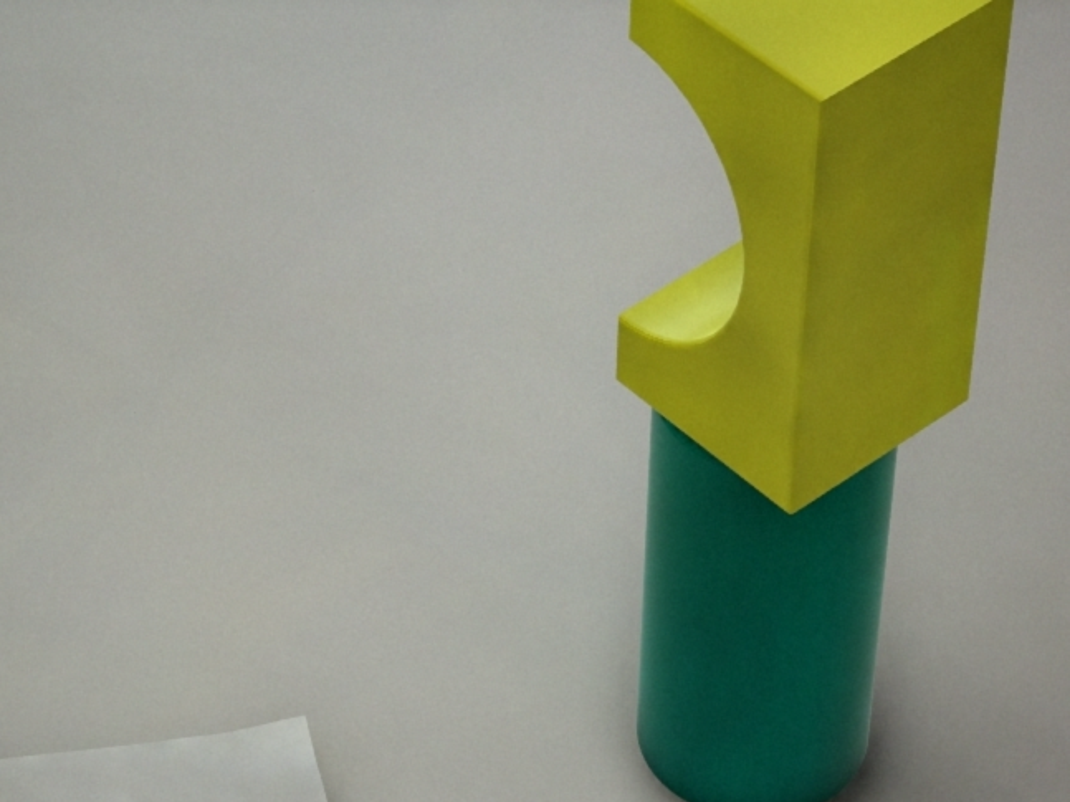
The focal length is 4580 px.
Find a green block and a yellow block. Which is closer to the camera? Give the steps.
Green block: at (758, 718), depth ≈ 54.3 cm
Yellow block: at (865, 248), depth ≈ 48.9 cm
Compare the depths: 48.9 < 54.3
Closer to the camera: yellow block
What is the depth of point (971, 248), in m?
0.50
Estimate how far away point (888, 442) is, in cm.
51.5
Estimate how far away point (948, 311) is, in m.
0.51
